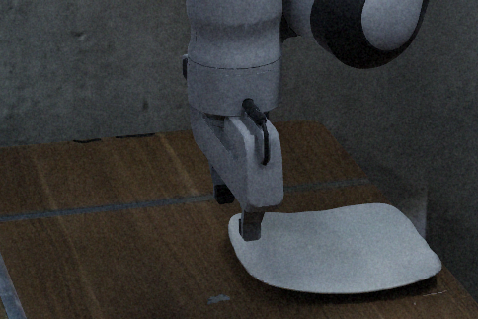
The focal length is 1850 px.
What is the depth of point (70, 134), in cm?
239.5
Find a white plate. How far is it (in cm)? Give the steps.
Pixel: (298, 254)
Opposite edges: (237, 258), (427, 243)
Size in the image = √((427 − 237)² + (258 − 243)²) = 191 px
True size ≈ 21.6 cm
Depth = focal length × true size / size in the image = 1850 × 21.6 / 191 = 209.2 cm
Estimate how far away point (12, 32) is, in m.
2.327
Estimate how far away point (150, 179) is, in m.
2.271
